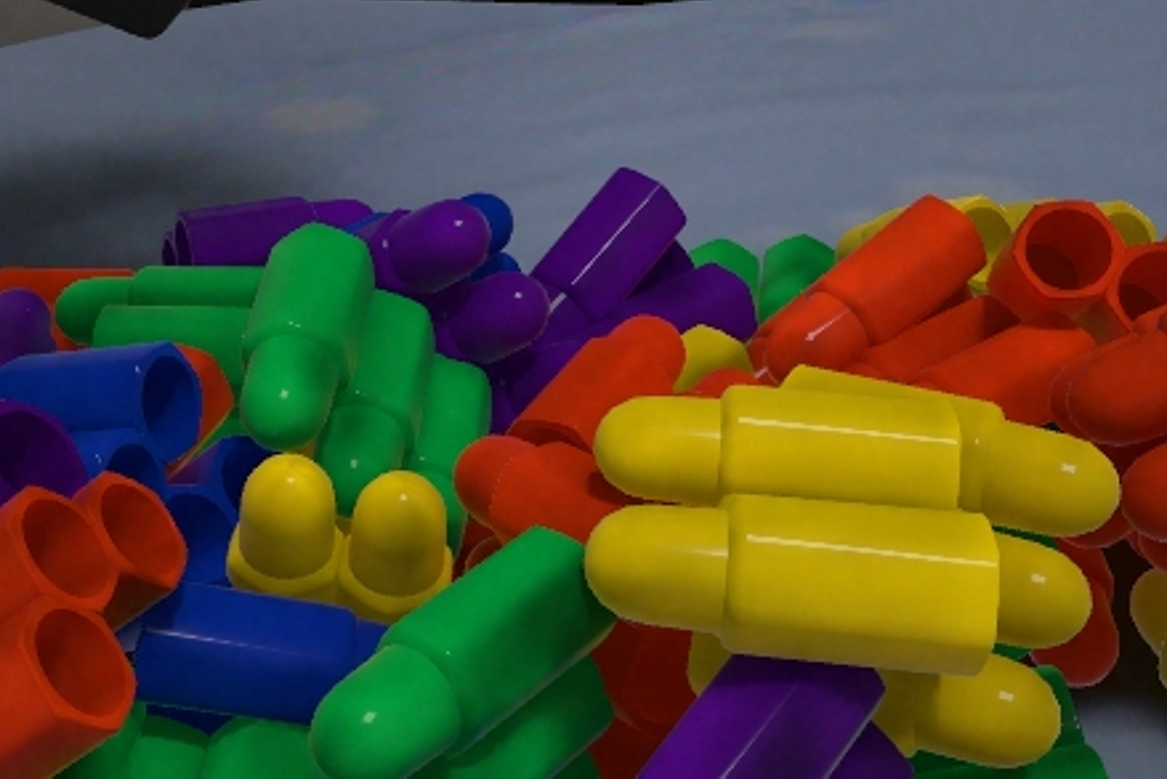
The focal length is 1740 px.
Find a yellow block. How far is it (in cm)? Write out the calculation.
Position in the image: (851, 580)
Edge pixels: (614, 511), (996, 541)
Apparent span = sqrt((996 - 614)^2 + (541 - 511)^2) = 383 px
Physical span ≈ 3.6 cm
Depth = focal length * physical span / apparent span = 1740 * 3.6 / 383 = 16.4 cm
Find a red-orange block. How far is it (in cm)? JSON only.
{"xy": [22, 695], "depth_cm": 16.8}
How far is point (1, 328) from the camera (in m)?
0.27
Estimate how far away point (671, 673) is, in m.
0.21
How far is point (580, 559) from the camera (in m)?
0.19
